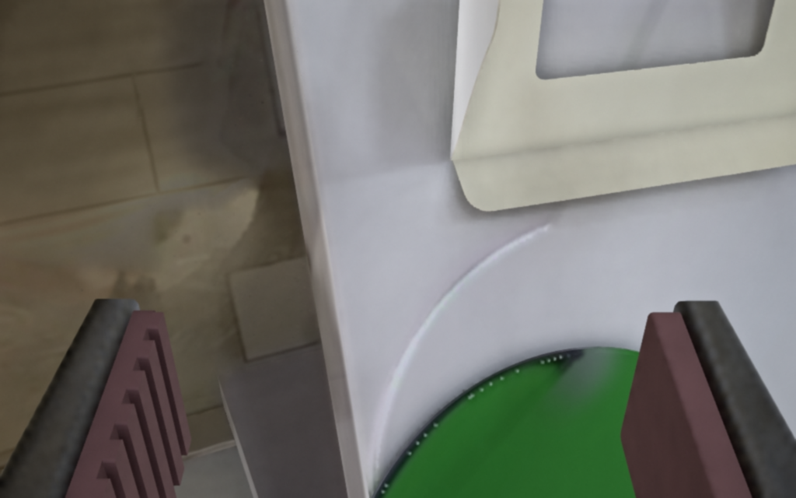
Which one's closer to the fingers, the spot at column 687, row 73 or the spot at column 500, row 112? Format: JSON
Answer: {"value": "spot at column 500, row 112"}
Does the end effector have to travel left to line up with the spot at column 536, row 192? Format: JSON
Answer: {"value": false}
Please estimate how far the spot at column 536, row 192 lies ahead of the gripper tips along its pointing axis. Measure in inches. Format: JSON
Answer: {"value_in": 5.8}
